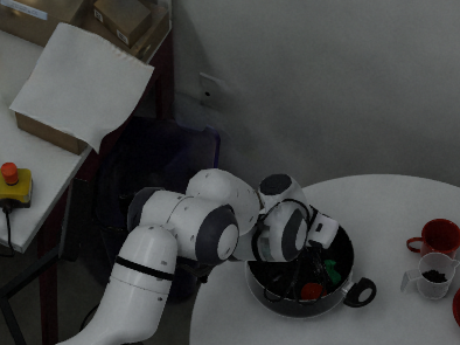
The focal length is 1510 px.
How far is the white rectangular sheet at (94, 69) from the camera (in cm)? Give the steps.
Actual size ~ 26.0 cm
Edges: (47, 42), (141, 96)
Size in the image = sqrt((141 - 47)**2 + (96 - 42)**2) = 108 px
Depth = focal length * actual size / size in the image = 1510 * 26.0 / 108 = 363.5 cm
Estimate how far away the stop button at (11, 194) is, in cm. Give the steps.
Actual size ~ 11.7 cm
Edges: (9, 213), (15, 165)
Size in the image = sqrt((15 - 9)**2 + (213 - 165)**2) = 48 px
Depth = focal length * actual size / size in the image = 1510 * 11.7 / 48 = 368.1 cm
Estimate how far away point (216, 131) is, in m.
4.130
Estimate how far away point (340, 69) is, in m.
3.798
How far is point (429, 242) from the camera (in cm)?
350.3
